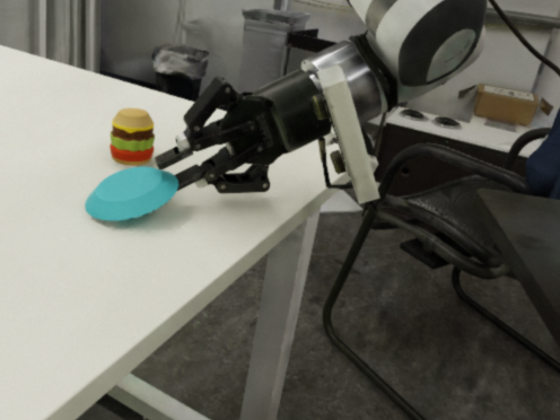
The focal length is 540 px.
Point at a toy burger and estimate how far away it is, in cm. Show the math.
Position in the image: (139, 125)
Edge pixels: (132, 107), (132, 165)
Apparent size = 165 - 107 = 58 px
Physical size ~ 6.9 cm
Distance = focal length * physical size / apparent size = 540 * 6.9 / 58 = 64.2 cm
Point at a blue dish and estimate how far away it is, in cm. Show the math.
Position in the image: (136, 193)
Edge pixels: (84, 205), (178, 181)
Apparent size = sqrt((178 - 84)**2 + (205 - 181)**2) = 97 px
Physical size ~ 9.6 cm
Distance = focal length * physical size / apparent size = 540 * 9.6 / 97 = 53.4 cm
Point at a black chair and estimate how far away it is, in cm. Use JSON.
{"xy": [432, 252], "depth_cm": 137.8}
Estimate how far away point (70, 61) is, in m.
2.344
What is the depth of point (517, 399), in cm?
151.9
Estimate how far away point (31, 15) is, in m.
2.084
